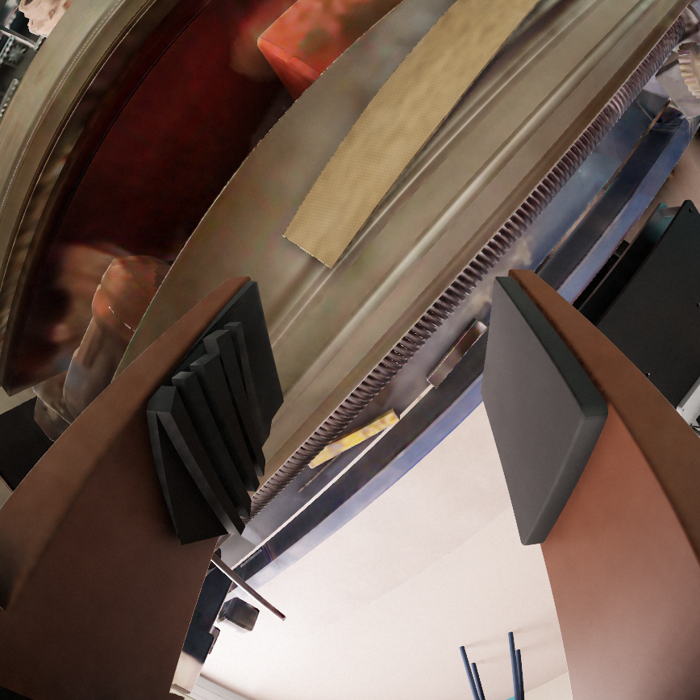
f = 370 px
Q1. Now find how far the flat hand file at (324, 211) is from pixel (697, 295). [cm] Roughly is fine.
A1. 81 centimeters

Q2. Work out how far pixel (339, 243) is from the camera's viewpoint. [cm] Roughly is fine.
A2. 12 centimeters

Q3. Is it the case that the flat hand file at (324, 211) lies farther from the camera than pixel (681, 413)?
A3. no

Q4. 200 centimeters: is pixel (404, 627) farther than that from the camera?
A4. no

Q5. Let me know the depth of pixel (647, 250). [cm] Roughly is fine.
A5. 57 centimeters

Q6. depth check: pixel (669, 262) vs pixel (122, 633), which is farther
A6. pixel (669, 262)

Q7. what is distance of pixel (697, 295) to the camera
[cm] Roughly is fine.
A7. 50 centimeters

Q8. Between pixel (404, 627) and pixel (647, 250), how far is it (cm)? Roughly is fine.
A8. 171 centimeters

